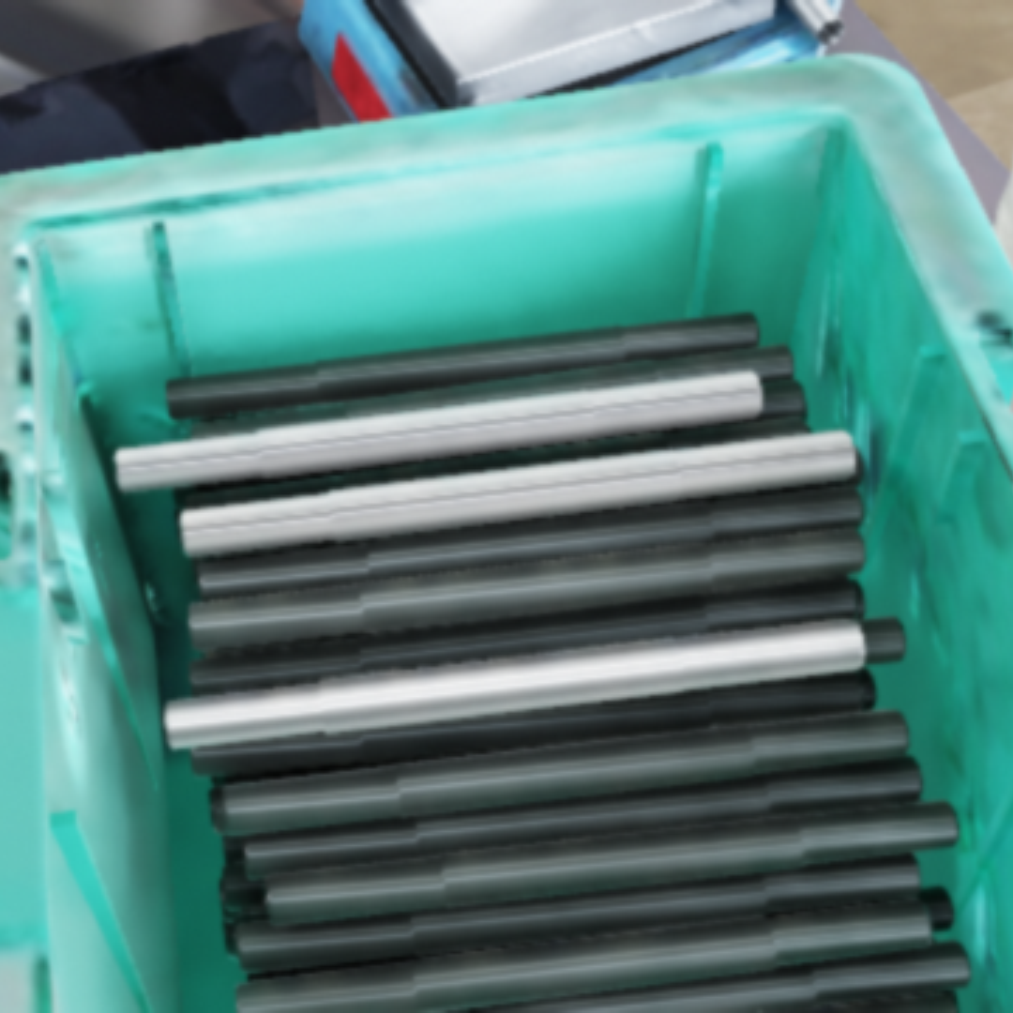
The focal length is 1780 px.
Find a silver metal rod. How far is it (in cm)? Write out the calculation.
Location: (234, 536)
Edges: (180, 534), (855, 453)
Span in the image = √((855 − 180)² + (534 − 453)²) = 680 px
Physical span ≈ 13.5 cm
Distance = focal length × physical span ÷ span in the image = 1780 × 13.5 ÷ 680 = 35.3 cm
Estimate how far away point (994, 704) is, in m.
0.335
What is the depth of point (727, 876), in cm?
35.2
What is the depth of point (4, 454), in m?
0.340
